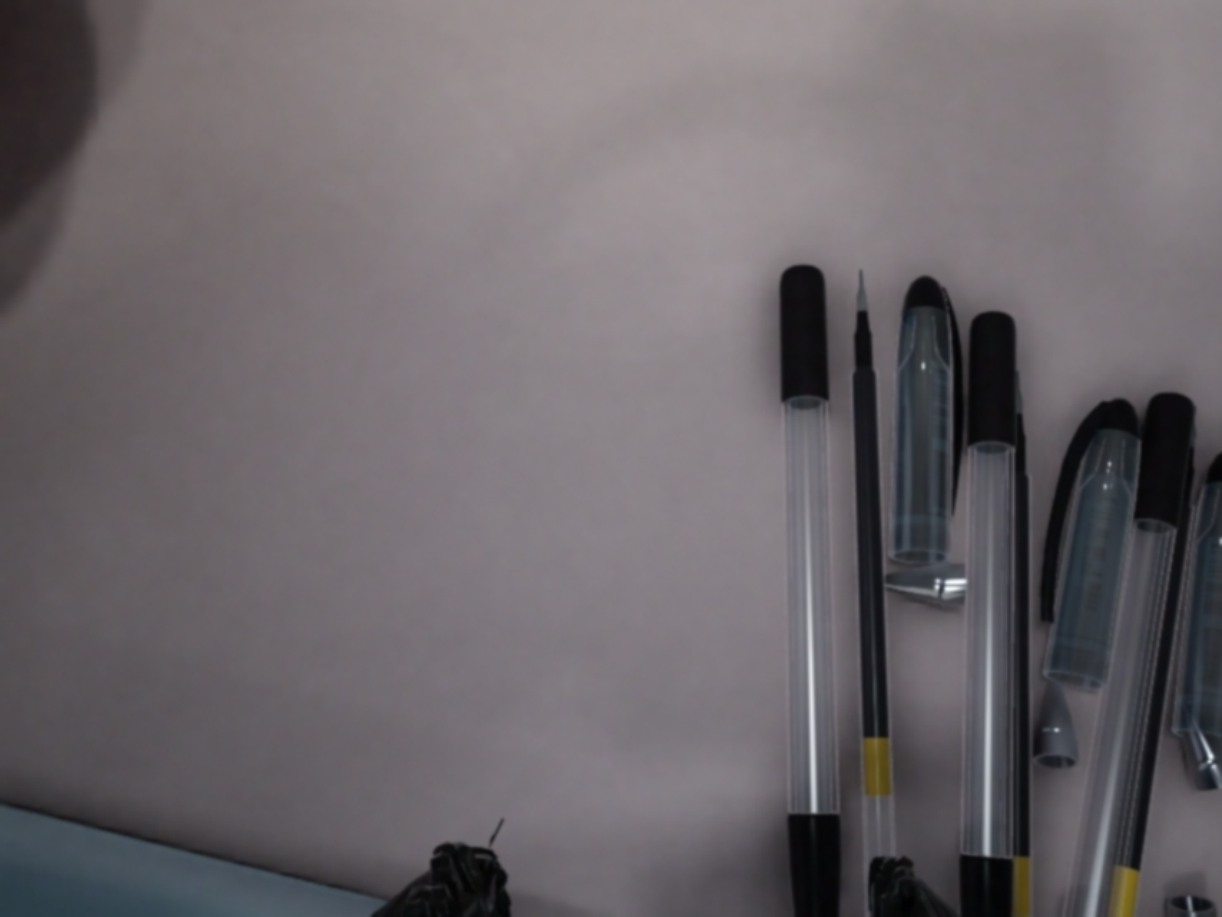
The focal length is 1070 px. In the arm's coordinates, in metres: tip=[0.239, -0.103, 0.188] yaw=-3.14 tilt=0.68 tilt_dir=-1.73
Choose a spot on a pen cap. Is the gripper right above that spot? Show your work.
Pen cap: pixel (1082, 618)
Going straight down, the gripper lands at: (621, 851)
Error right in the image ≈ 0.082 m
Error up in the image ≈ 0.046 m
Image right, in the arm's axes = (cos(yaw), sin(yaw)) = (cos(-3.14), sin(-3.14)) = (-1.000, -0.002)
Image up, in the arm's axes = (-sin(yaw), cos(yaw)) = (0.002, -1.000)
Move = error right · image right + error up · image up = 0.082 · (-1.000, -0.002) + 0.046 · (0.002, -1.000) = (-0.082, -0.046) m
Goal = tip + move = (0.239, -0.103) + (-0.082, -0.046) = (0.157, -0.149) m
Distance to move = √((-0.082)² + (-0.046)²) = 0.094 m
Lined up (within 0.02 m)? 0.094 ≥ 0.02, so no
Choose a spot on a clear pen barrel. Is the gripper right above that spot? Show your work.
Clear pen barrel: pixel (801, 399)
Going straight down, the gripper lands at: (621, 851)
Error right in the image ≈ 0.027 m
Error up in the image ≈ 0.085 m
Image right, in the arm's axes = (cos(yaw), sin(yaw)) = (cos(-3.14), sin(-3.14)) = (-1.000, -0.002)
Image up, in the arm's axes = (-sin(yaw), cos(yaw)) = (0.002, -1.000)
Move = error right · image right + error up · image up = 0.027 · (-1.000, -0.002) + 0.085 · (0.002, -1.000) = (-0.027, -0.085) m
Goal = tip + move = (0.239, -0.103) + (-0.027, -0.085) = (0.212, -0.188) m
Distance to move = √((-0.027)² + (-0.085)²) = 0.089 m
Lined up (within 0.02 m)? 0.089 ≥ 0.02, so no
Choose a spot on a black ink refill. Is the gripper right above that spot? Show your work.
Black ink refill: pixel (873, 596)
Going straight down, the gripper lands at: (621, 851)
Error right in the image ≈ 0.043 m
Error up in the image ≈ 0.048 m
Image right, in the arm's axes = (cos(yaw), sin(yaw)) = (cos(-3.14), sin(-3.14)) = (-1.000, -0.002)
Image up, in the arm's axes = (-sin(yaw), cos(yaw)) = (0.002, -1.000)
Move = error right · image right + error up · image up = 0.043 · (-1.000, -0.002) + 0.048 · (0.002, -1.000) = (-0.043, -0.048) m
Goal = tip + move = (0.239, -0.103) + (-0.043, -0.048) = (0.196, -0.151) m
Distance to move = √((-0.043)² + (-0.048)²) = 0.064 m
Lined up (within 0.02 m)? 0.064 ≥ 0.02, so no
